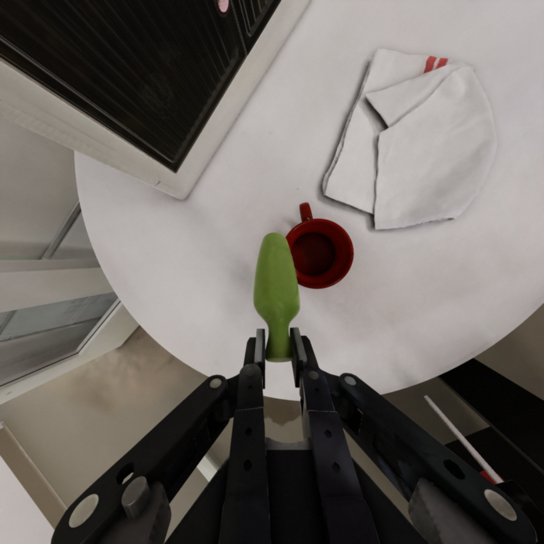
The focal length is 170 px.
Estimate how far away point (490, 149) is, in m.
0.219
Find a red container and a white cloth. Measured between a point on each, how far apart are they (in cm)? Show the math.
Red container: at (325, 253), depth ~ 29.8 cm
White cloth: at (440, 159), depth ~ 23.7 cm
Gap in the image plane ~ 18.6 cm
Depth gap = 29.8 - 23.7 = 6.1 cm
Straight-line distance = sqrt(gap in the image plane**2 + depth gap**2) = sqrt(18.6**2 + 6.1**2) = 19.6 cm
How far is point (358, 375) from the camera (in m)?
0.310
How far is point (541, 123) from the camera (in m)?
0.233
